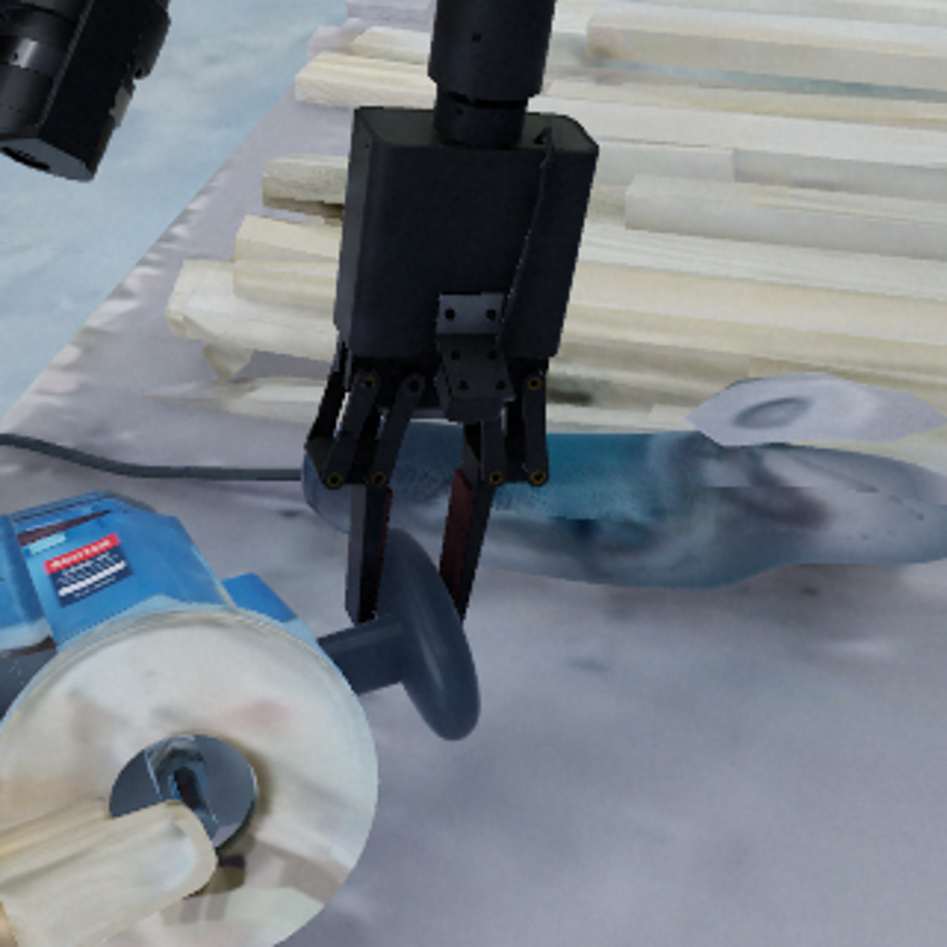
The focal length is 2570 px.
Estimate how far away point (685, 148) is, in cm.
141.1
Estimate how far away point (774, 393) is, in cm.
123.5
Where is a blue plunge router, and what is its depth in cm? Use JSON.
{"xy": [175, 739], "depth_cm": 105.6}
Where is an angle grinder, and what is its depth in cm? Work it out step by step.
Position in the image: (632, 532)
Edges: (710, 398), (734, 584)
Size in the image = √((734 - 710)² + (584 - 398)²) = 188 px
Actual size ≈ 9.2 cm
Depth = focal length × actual size / size in the image = 2570 × 9.2 / 188 = 125.8 cm
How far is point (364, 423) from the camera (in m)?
1.11
